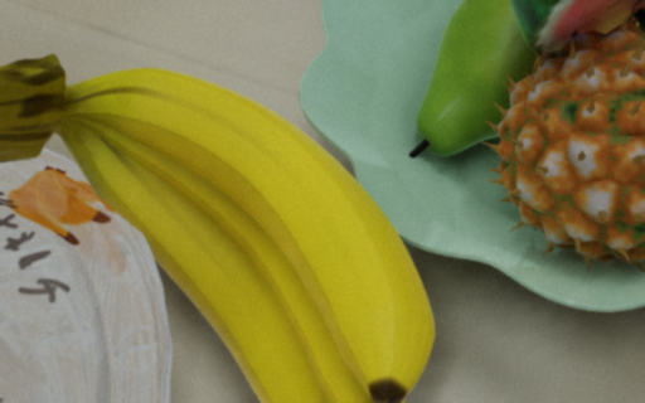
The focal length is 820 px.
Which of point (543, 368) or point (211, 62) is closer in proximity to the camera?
point (543, 368)

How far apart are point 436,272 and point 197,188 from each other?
4.30 inches

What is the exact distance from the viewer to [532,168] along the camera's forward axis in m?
0.30

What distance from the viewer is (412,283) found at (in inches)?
10.26

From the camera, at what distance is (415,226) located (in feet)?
1.02

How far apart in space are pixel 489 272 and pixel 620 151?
0.09m

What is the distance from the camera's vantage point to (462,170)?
385 mm

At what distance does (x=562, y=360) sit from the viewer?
0.33m

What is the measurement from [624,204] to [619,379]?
7.8 cm

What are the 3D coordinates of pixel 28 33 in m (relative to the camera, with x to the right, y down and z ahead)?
(-0.166, -0.095, 0.465)

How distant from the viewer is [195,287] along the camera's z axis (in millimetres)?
322

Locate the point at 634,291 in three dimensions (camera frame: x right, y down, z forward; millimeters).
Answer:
(109, 31, 287)

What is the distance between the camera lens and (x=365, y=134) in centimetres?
35.6

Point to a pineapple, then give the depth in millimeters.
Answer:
(588, 119), 284 millimeters

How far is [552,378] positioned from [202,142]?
165 millimetres

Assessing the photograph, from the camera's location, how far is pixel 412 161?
364 millimetres

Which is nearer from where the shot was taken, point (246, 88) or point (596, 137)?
point (596, 137)

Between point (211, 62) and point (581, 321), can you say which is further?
point (211, 62)
